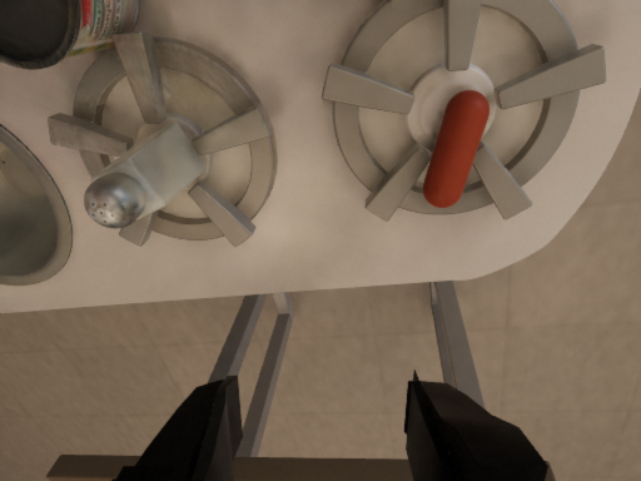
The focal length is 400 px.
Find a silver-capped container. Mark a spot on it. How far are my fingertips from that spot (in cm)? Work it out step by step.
Where the fingertips would meet: at (323, 399), depth ≈ 12.9 cm
Silver-capped container: at (179, 165), depth ≈ 22.9 cm
Ahead = object depth − fingertip depth = 22.9 − 12.9 = 10.0 cm
Right of the fingertips ≈ -8.1 cm
Down from the fingertips ≈ -9.3 cm
Distance = √(ahead² + right² + down²) = √(10.0² + (-8.1)² + (-9.3)²) = 15.9 cm
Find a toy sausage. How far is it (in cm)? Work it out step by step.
Position in the image: (456, 119)
Opposite edges: (435, 206), (474, 90)
Apparent size = √((474 − 435)² + (206 − 90)²) = 122 px
True size ≈ 6.1 cm
Distance from the camera = focal length × true size ÷ apparent size = 400 × 6.1 ÷ 122 = 20.0 cm
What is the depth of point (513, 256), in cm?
27.6
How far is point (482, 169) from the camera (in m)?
0.22
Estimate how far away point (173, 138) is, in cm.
23.2
